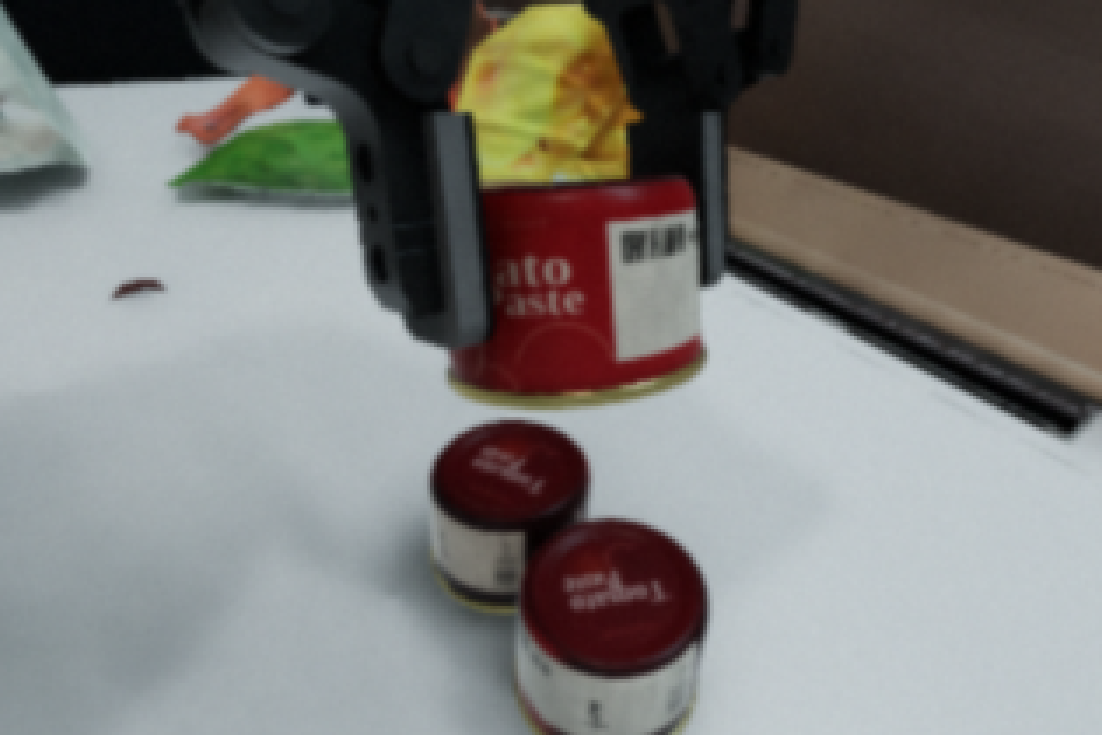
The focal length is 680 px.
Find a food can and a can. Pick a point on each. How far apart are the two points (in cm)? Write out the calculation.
Food can: pixel (585, 257), depth ≈ 11.2 cm
Can: pixel (547, 474), depth ≈ 21.7 cm
Gap across the image ≈ 6.4 cm
Depth gap = 21.7 - 11.2 = 10.5 cm
Straight-line distance = √(gap across the image² + depth gap²) = √(6.4² + 10.5²) = 12.3 cm
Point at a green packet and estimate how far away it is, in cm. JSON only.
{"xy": [320, 141], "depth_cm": 49.6}
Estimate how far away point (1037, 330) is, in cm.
38.0
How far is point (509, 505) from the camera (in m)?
0.20
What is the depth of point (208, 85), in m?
0.80
